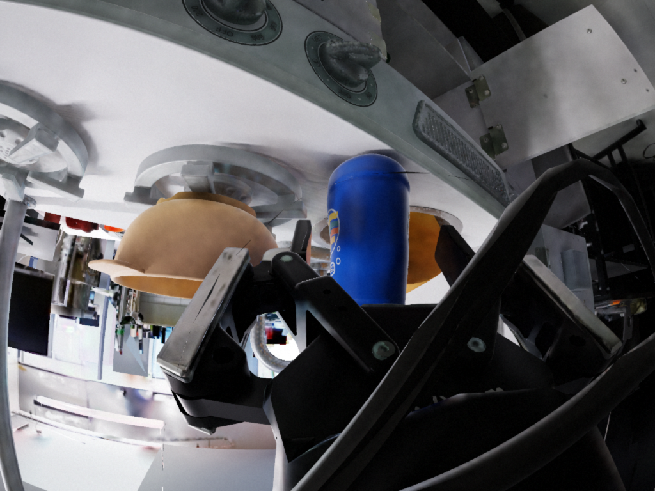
Operator: Is the cabinet door located at (547, 94) leftward or rightward of the gripper? Tell me briefly.
Robot: Pretty sure it's right.
Operator: Can you tell me how I should move the hand, sideways, vertically and forward or back, to get to the oven knob located at (354, 71)? Tell me briefly.
Robot: The move is 1.1 centimeters left, 8.6 centimeters up and 3.3 centimeters forward.
Operator: How much reach is still needed along the approach axis to get level with the cabinet door located at (547, 94)? Tell me briefly.
Robot: Close to 19.6 centimeters.
Operator: If I want the fingers aimed exactly at the spot at pixel (329, 261), how do I shift them without going forward? Tell me briefly.
Robot: Roughly 2.4 centimeters left and 13.3 centimeters down.
Operator: Find the left/right offset of the spot at pixel (212, 133) relative to the tips of the gripper. Tell me briefly.
Robot: Should be 9.0 centimeters left.
Operator: I want to know the distance between the gripper fingertips and the spot at pixel (380, 102). Tell me briefly.
Robot: Looks like 8.6 centimeters.
Operator: What's the approach distance from the fingertips to the spot at pixel (212, 133)? Tell me briefly.
Robot: 1.5 centimeters in the pointing direction.
